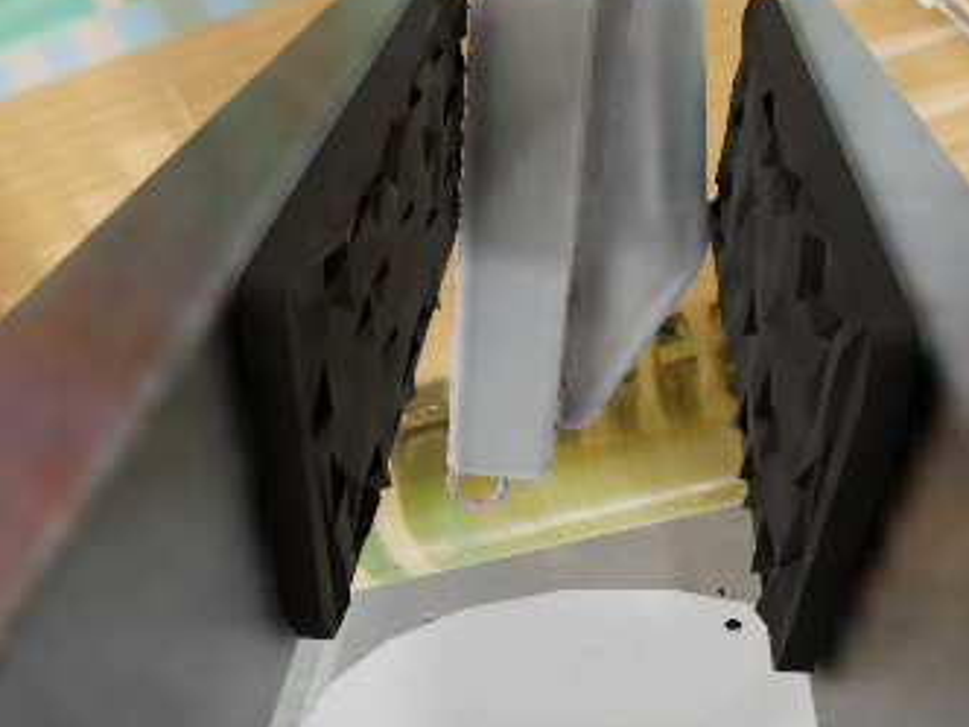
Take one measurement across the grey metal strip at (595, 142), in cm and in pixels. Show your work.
Physical size ≈ 2.1 cm
Opposite edges: (464, 136), (705, 147)
Size in pixels = √((705 - 464)² + (147 - 136)²) = 241 px
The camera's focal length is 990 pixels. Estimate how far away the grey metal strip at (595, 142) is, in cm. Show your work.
Depth = focal length · physical size / size in pixels = 990 · 2.1 / 241 = 8.6 cm
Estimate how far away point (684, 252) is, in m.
0.093
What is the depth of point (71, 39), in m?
0.240
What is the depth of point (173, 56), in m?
0.242
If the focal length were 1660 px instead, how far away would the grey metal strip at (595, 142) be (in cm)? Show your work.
Depth = focal length · physical size / size in pixels = 1660 · 2.1 / 241 = 14.5 cm
